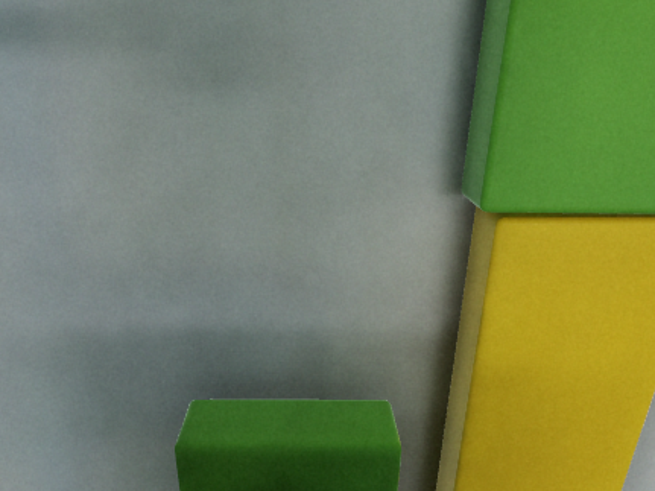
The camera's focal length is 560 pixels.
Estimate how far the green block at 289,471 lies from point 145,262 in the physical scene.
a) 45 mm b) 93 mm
a
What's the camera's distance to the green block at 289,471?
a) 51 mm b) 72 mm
b
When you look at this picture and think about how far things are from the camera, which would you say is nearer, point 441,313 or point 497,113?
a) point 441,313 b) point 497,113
b
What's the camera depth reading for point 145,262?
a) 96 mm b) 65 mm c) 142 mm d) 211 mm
a
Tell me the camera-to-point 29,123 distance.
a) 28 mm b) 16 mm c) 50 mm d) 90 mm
d
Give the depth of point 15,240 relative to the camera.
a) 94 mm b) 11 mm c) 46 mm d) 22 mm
a
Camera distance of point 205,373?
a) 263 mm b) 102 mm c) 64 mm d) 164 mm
b
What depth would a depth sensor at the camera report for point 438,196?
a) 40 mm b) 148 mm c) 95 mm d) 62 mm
c
